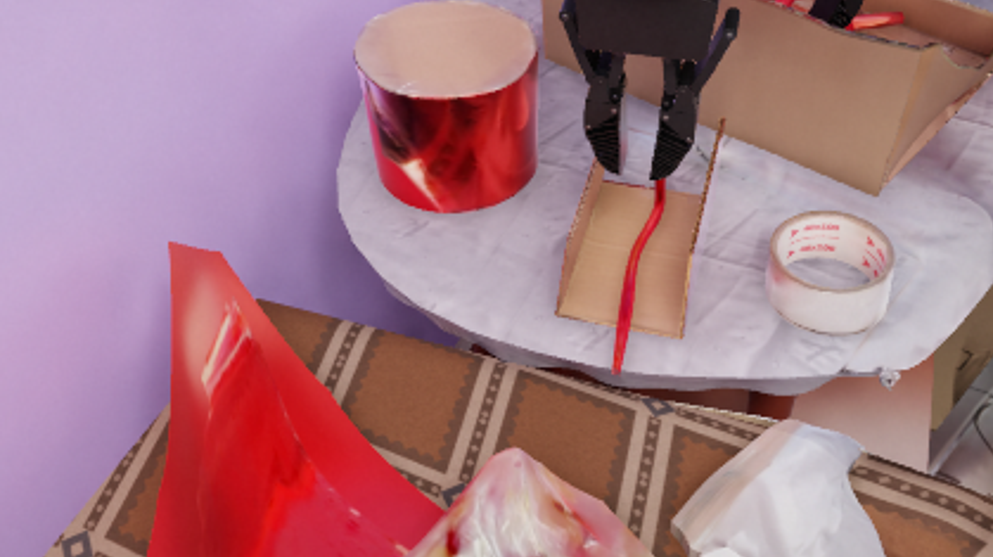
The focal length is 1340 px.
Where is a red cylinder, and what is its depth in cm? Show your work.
Position in the image: (423, 122)
Opposite edges: (445, 0), (445, 213)
Apparent span = 213 - 0 = 213 px
Actual span ≈ 17.2 cm
Distance from the camera = focal length · actual span / apparent span = 1340 · 17.2 / 213 = 108.2 cm
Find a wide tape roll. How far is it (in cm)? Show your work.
Position in the image: (844, 235)
Opposite edges: (768, 261), (890, 284)
Apparent span = √((890 - 768)² + (284 - 261)²) = 124 px
Actual span ≈ 8.2 cm
Distance from the camera = focal length · actual span / apparent span = 1340 · 8.2 / 124 = 88.6 cm
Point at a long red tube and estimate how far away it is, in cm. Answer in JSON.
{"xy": [624, 337], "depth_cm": 92.3}
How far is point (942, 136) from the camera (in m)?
1.093
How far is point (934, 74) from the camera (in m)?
0.981
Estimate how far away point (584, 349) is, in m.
0.934
